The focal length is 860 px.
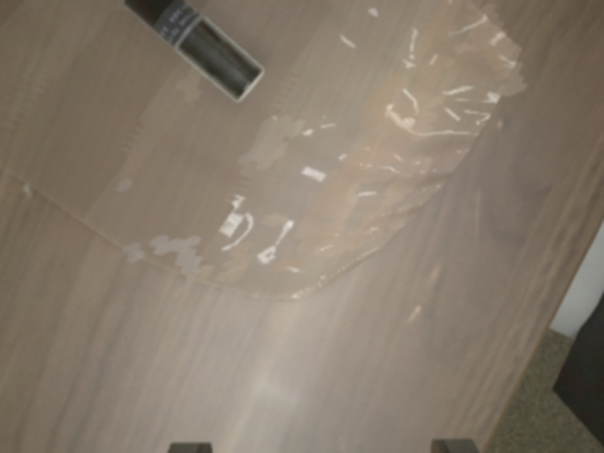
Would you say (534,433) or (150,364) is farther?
(534,433)

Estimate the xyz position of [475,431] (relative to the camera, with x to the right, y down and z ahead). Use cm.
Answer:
(7.9, 9.4, 38.9)

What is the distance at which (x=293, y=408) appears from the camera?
1.277ft

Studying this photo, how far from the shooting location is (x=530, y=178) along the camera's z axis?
0.376m

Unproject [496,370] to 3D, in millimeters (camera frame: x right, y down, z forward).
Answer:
(88, 65, 386)

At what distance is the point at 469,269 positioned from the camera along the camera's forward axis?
38.1 centimetres

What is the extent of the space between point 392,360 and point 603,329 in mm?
534

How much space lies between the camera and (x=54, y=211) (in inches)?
14.98

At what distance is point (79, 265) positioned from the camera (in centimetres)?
38.3

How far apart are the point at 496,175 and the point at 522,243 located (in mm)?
33

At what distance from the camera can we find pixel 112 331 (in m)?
0.386

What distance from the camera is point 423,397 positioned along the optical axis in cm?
38.8

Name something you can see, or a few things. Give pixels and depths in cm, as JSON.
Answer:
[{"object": "small black cylinder", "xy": [220, 57], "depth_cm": 35.1}]

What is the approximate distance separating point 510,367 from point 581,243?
0.064 metres

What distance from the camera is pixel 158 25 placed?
13.86 inches

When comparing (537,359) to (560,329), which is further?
(537,359)

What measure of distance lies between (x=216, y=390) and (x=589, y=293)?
23.73 inches

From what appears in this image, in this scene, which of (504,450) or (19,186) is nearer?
(19,186)
